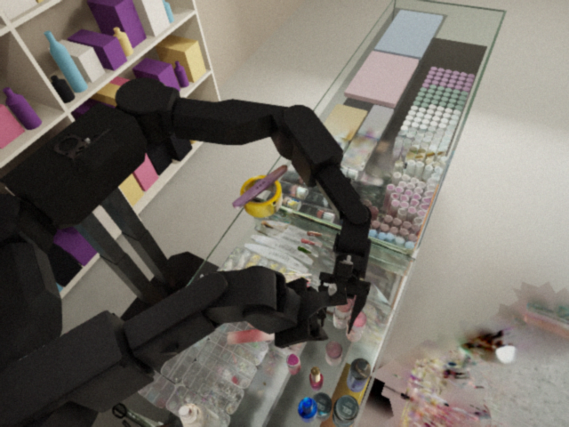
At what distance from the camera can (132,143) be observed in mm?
833

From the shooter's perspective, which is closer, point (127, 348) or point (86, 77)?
point (127, 348)

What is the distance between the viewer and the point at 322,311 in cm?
65.8

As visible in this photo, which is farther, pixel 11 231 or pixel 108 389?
pixel 11 231

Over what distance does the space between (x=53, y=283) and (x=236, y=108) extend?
520mm

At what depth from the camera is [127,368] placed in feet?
1.561

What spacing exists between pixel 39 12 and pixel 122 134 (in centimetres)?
109.4

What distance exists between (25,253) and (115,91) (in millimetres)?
1581

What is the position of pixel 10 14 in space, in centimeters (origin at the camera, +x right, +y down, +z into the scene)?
(-102.7, -74.4, 141.0)

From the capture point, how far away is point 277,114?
883mm

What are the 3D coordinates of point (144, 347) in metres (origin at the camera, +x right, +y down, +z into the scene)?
(-0.185, 0.177, 0.498)

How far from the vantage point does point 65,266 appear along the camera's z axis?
200.7cm

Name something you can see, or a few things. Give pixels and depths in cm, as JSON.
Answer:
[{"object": "yellow tape roll", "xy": [271, 205], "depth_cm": 94.4}, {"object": "blue polish bottle", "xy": [308, 418], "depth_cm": 65.1}, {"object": "purple nail file", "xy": [263, 183], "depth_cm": 96.0}]

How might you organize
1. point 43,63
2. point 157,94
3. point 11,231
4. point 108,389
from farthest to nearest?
point 43,63, point 157,94, point 11,231, point 108,389

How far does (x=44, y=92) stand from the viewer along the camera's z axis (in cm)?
165.2

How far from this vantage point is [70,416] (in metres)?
0.479

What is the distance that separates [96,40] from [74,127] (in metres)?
1.292

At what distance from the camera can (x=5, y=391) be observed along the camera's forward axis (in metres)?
0.457
